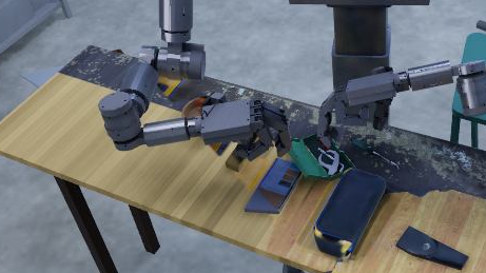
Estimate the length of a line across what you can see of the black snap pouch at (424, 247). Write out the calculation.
True size ≈ 14.0 cm
Opposite edges: (401, 236), (463, 267)
Size in pixels = √((463 − 401)² + (267 − 236)²) = 69 px
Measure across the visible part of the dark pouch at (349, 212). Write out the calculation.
True size ≈ 10.0 cm
Opposite edges: (326, 201), (367, 222)
Size in pixels = √((367 − 326)² + (222 − 201)²) = 46 px
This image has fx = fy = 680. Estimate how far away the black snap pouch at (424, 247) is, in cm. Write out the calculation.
Distance from the camera = focal length × true size / size in pixels = 680 × 14.0 / 69 = 138.0 cm
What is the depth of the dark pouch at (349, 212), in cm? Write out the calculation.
Distance from the camera = focal length × true size / size in pixels = 680 × 10.0 / 46 = 147.8 cm
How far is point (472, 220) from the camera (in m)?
1.451
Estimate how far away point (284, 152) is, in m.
1.460
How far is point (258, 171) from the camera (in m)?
1.614
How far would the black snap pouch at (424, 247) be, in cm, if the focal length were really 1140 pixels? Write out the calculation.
Distance from the camera = focal length × true size / size in pixels = 1140 × 14.0 / 69 = 231.3 cm
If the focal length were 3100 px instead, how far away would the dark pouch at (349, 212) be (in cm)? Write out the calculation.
Distance from the camera = focal length × true size / size in pixels = 3100 × 10.0 / 46 = 673.9 cm
